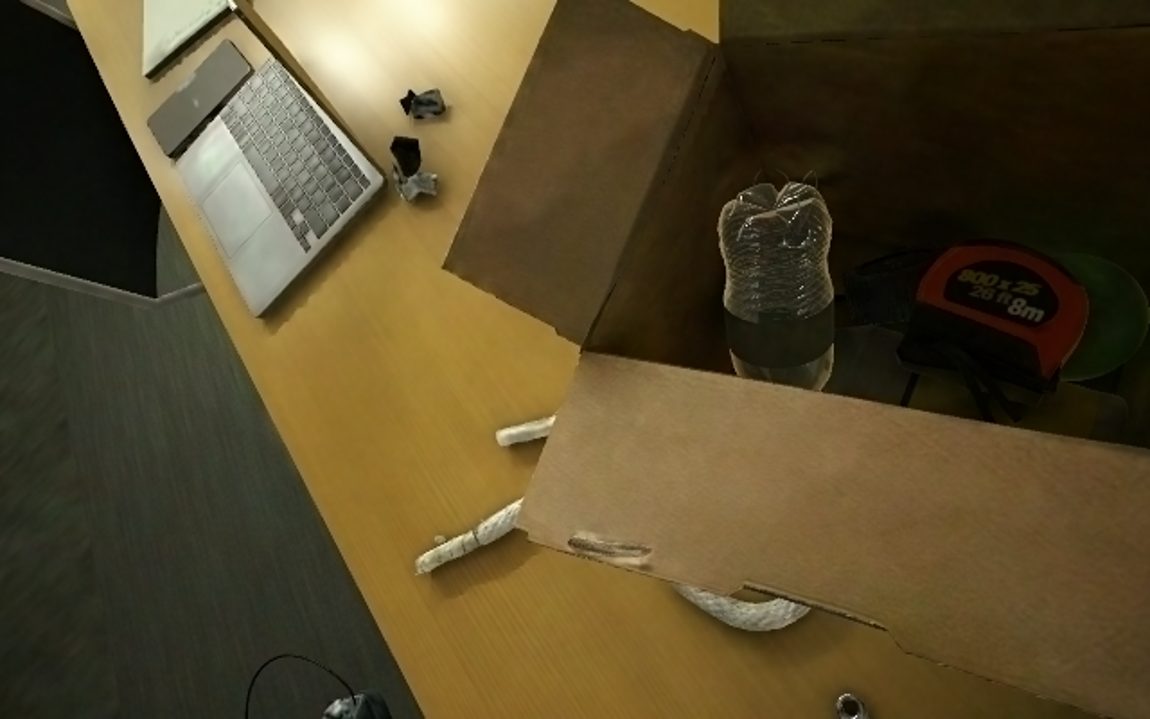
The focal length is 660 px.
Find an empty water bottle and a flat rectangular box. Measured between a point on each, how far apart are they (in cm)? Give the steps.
Empty water bottle: pixel (771, 283), depth ≈ 36.4 cm
Flat rectangular box: pixel (196, 99), depth ≈ 89.1 cm
Offset in the image plane ≈ 69.6 cm
Depth offset = 89.1 - 36.4 = 52.7 cm
Distance = √(offset in the image plane² + depth offset²) = √(69.6² + 52.7²) = 87.3 cm
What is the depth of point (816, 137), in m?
0.371
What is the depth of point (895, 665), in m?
0.416
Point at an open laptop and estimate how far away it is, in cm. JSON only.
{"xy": [311, 168], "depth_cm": 75.0}
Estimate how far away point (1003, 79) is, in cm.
28.8
